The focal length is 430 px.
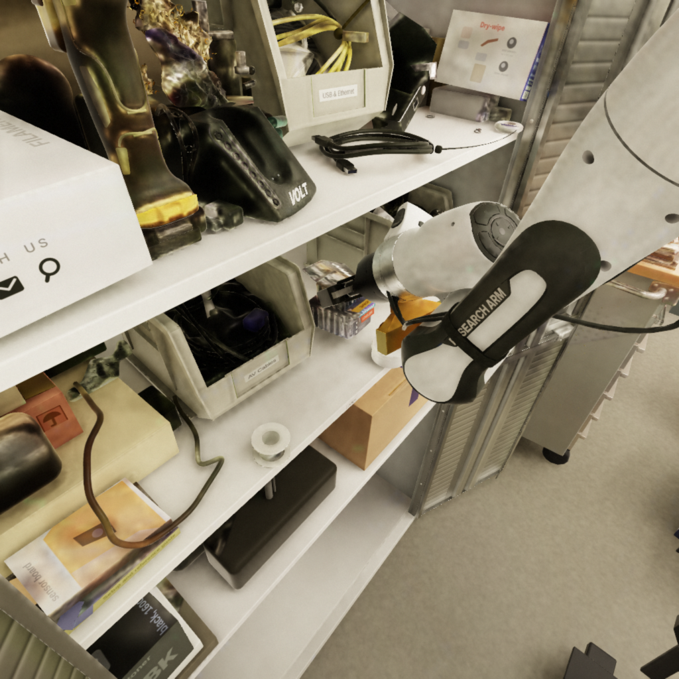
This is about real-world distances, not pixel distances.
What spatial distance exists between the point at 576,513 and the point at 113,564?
5.430ft

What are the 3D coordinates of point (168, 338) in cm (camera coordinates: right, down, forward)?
(-19.9, -0.1, 49.8)

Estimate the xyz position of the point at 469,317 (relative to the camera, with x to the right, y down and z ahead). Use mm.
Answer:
(114, -20, 376)

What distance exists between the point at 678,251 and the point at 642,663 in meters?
1.174

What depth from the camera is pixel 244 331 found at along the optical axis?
0.637 m

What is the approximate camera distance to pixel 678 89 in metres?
0.229

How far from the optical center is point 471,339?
1.275 feet

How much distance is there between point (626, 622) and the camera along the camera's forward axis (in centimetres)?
131.8

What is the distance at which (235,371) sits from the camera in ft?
1.879

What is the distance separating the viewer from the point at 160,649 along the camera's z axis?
549 mm

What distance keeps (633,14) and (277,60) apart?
58.0 cm

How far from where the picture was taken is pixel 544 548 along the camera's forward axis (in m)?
1.483

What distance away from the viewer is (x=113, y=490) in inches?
19.45

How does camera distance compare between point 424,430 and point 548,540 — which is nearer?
point 424,430

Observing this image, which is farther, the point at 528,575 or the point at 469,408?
the point at 528,575

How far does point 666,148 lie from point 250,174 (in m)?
0.295

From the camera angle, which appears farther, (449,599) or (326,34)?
(449,599)
